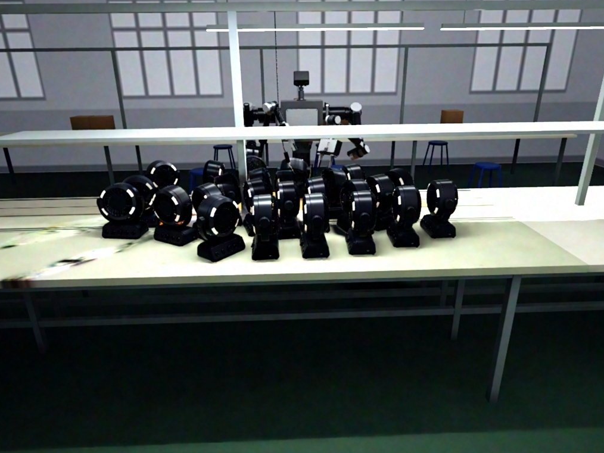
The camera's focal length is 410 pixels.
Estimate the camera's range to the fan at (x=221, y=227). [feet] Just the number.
6

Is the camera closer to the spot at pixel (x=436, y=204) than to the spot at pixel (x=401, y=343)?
Yes.

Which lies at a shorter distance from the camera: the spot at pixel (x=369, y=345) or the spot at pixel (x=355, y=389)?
spot at pixel (x=355, y=389)

